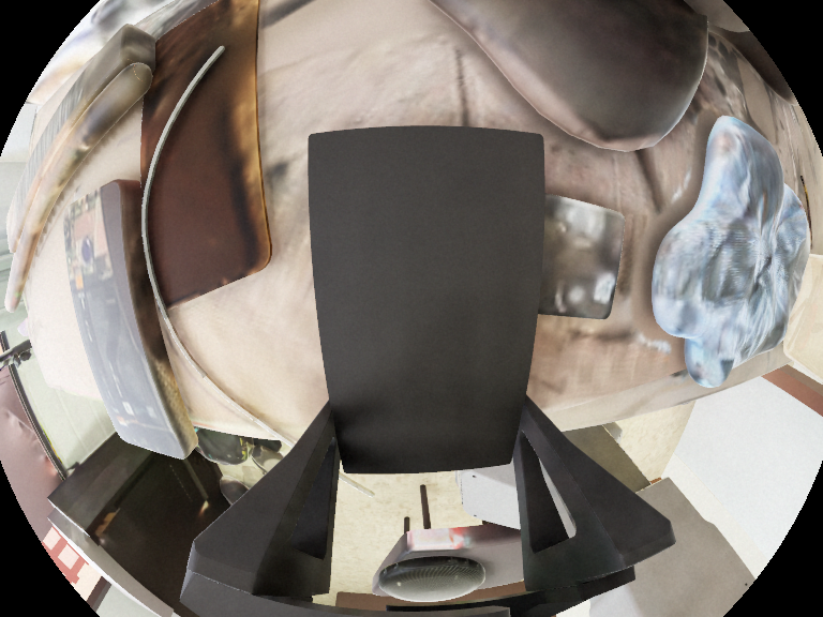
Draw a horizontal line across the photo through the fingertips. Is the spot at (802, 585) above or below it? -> below
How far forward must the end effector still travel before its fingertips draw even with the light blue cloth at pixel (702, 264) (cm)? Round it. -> 2
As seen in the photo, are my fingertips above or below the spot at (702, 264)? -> below
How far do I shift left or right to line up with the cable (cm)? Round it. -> 10 to the left
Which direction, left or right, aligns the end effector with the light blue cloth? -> right
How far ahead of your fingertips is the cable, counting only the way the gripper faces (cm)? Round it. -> 1
